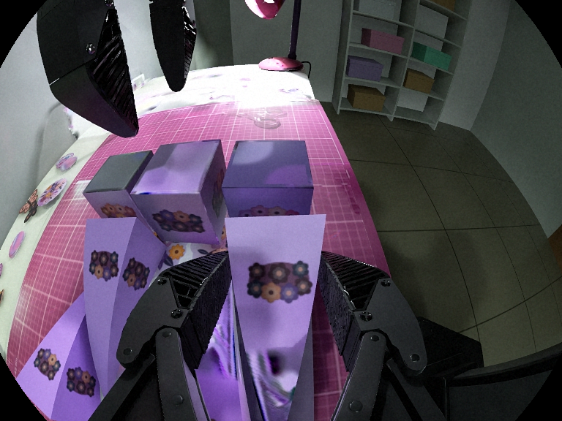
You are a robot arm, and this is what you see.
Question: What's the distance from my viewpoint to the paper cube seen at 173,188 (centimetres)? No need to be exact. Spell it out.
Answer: fourteen centimetres

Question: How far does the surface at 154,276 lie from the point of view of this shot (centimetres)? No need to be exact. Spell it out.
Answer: sixteen centimetres

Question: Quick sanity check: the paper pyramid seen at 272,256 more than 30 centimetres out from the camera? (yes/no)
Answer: no

